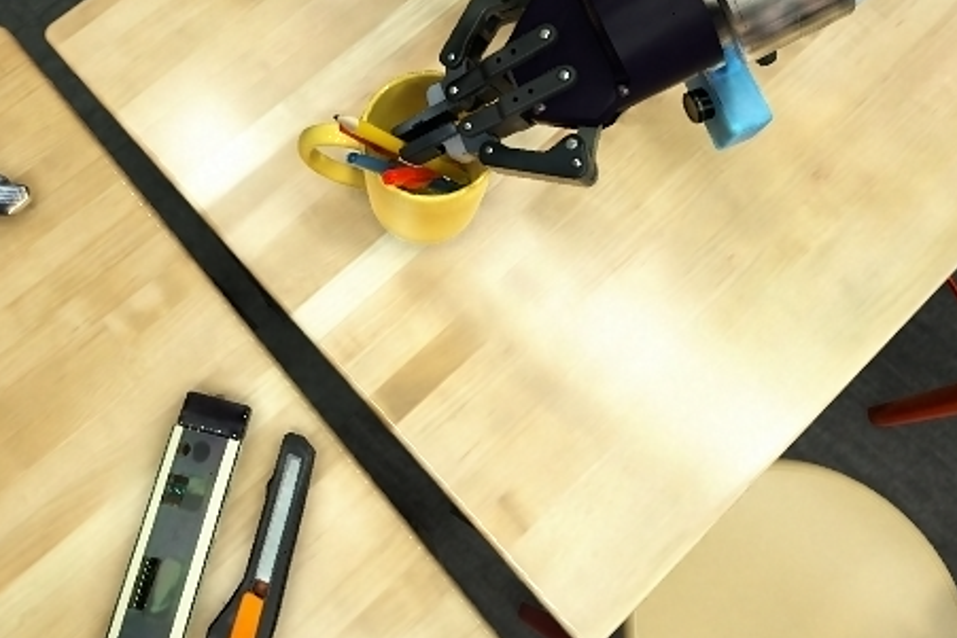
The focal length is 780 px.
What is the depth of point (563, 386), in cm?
52.2
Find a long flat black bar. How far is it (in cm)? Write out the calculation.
Pixel: (166, 533)
Opposite edges: (127, 567), (201, 589)
Apparent size = √((201 - 127)² + (589 - 567)²) = 77 px
Actual size ≈ 4.7 cm
Depth = focal length · actual size / apparent size = 780 · 4.7 / 77 = 47.6 cm
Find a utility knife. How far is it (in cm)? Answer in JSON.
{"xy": [289, 482], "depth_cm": 49.6}
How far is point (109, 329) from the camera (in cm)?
54.0
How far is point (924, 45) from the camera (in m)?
0.591
